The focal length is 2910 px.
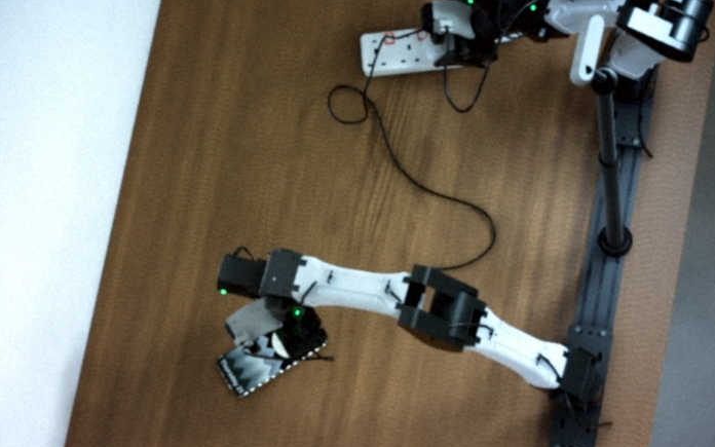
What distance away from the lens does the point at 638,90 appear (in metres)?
4.45

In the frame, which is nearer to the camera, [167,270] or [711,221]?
[167,270]

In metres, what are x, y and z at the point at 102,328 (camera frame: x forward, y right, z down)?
(4.537, -0.399, 0.164)

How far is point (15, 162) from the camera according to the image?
12.991 feet

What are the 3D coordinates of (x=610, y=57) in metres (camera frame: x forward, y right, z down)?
(4.375, 0.381, -0.250)

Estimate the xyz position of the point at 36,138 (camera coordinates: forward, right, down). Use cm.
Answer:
(404.6, -44.7, -11.9)

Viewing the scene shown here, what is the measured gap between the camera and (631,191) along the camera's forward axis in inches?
176.99

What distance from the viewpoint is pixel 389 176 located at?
455.3 centimetres

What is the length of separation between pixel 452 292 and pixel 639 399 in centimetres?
47.2

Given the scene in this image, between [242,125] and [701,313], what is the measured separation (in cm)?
105.9

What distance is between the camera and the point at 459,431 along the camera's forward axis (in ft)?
14.56

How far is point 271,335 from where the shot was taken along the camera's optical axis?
4.50 meters

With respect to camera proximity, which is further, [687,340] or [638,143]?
[687,340]

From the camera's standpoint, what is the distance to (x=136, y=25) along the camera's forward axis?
4.53m

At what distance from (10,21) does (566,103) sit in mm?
1075

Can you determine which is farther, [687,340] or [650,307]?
[687,340]

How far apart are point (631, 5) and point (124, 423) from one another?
3.384 feet

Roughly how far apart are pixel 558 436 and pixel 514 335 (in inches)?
10.48

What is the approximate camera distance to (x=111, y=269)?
14.959 ft

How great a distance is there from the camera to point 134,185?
459.1 centimetres

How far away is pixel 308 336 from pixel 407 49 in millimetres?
517
